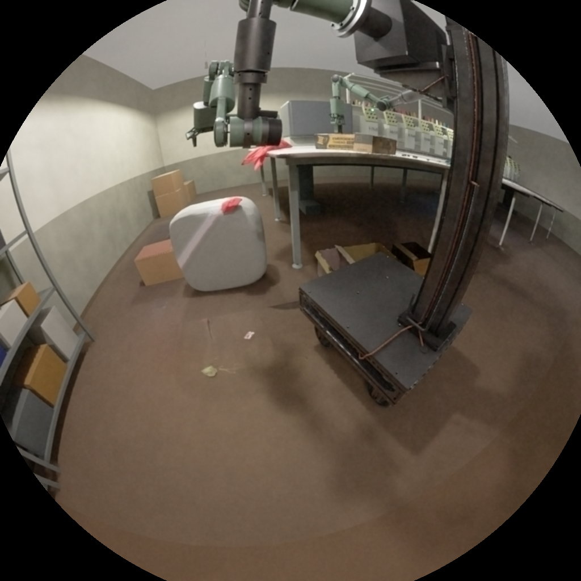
- more remote of the point at (x=332, y=152) and the point at (x=390, y=450): the point at (x=332, y=152)
- closer to camera (the point at (x=481, y=226) vs the point at (x=142, y=287)): the point at (x=481, y=226)
- range to the point at (x=275, y=175): 2.15 metres
- the point at (x=307, y=188) depth value: 2.64 metres
- spatial distance the point at (x=481, y=226) to the point at (x=275, y=175): 2.19 metres
- the point at (x=499, y=281) distance from viewpoint: 1.37 metres
